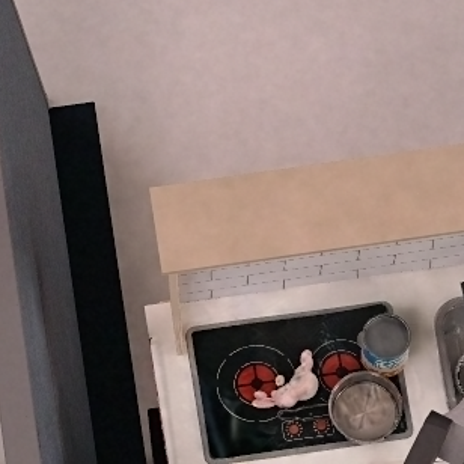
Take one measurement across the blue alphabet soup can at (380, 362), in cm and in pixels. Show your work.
Actual size ~ 5.7 cm
Edges: (363, 362), (406, 364)
Size in pixels = sqrt((406 - 363)**2 + (364 - 362)**2) = 43 px
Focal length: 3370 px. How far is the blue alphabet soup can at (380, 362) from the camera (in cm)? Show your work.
Distance = focal length * actual size / size in pixels = 3370 * 5.7 / 43 = 446.7 cm
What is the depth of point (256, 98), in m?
5.37
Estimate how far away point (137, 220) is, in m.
5.30
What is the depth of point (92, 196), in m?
5.31
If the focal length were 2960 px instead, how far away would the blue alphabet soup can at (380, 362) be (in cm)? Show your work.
Distance = focal length * actual size / size in pixels = 2960 * 5.7 / 43 = 392.4 cm
